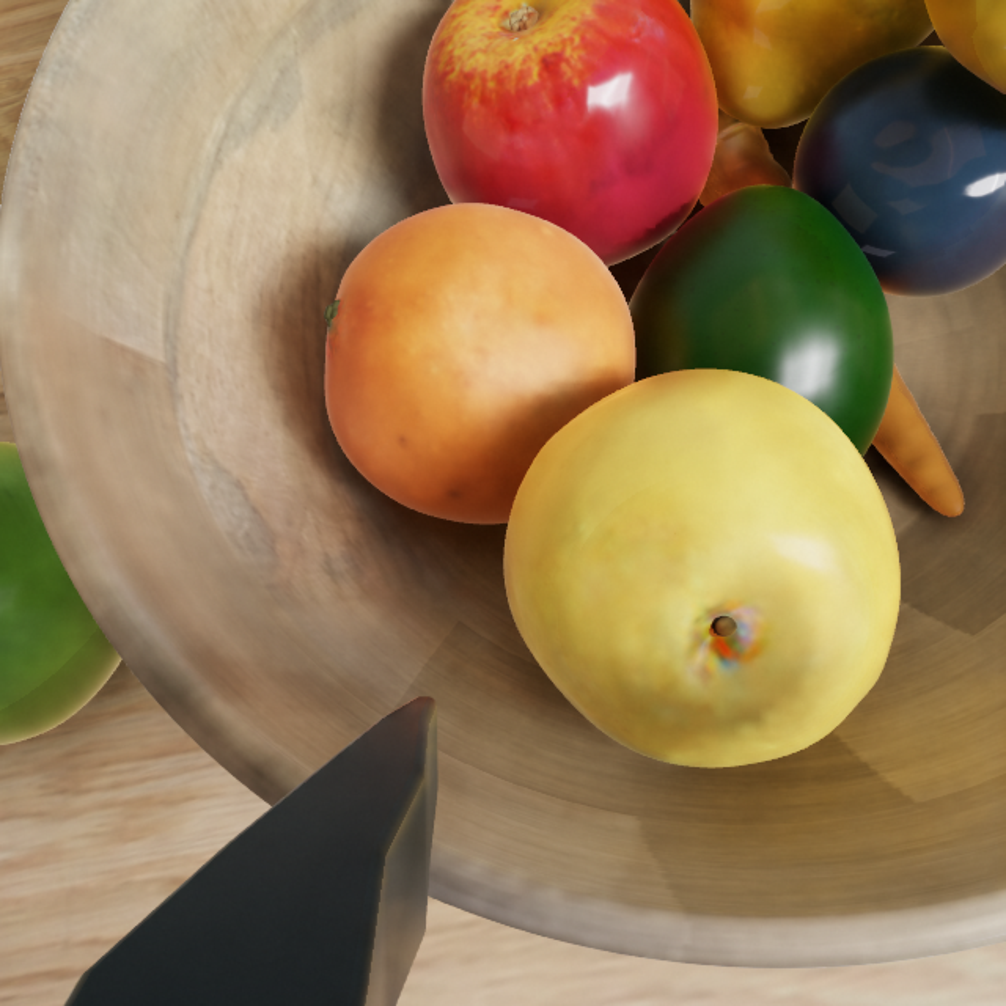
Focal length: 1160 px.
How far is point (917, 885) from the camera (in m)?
0.190
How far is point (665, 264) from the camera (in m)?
0.273
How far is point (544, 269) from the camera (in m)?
0.249
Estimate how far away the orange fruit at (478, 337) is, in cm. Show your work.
True size: about 7.1 cm
Endpoints: (358, 471), (571, 234)
Apparent size = sqrt((571 - 358)^2 + (471 - 234)^2) = 319 px
Depth = focal length * true size / apparent size = 1160 * 7.1 / 319 = 25.8 cm
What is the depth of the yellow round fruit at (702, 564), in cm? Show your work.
True size: about 7.3 cm
Endpoints: (595, 403), (820, 740)
Apparent size = sqrt((820 - 595)^2 + (740 - 403)^2) = 405 px
Depth = focal length * true size / apparent size = 1160 * 7.3 / 405 = 20.9 cm
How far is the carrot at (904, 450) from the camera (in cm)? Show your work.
True size: about 1.3 cm
Endpoints: (887, 460), (933, 435)
Apparent size = sqrt((933 - 887)^2 + (460 - 435)^2) = 52 px
Depth = focal length * true size / apparent size = 1160 * 1.3 / 52 = 29.0 cm
